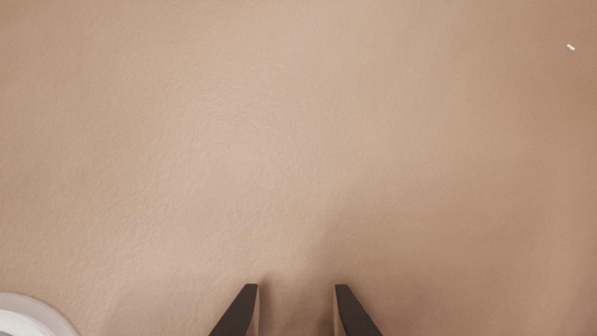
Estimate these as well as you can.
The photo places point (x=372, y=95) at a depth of 0.152 meters.
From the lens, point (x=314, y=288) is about 0.142 meters away.
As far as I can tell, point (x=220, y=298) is 0.141 meters from the camera.
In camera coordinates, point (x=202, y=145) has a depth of 0.149 meters.
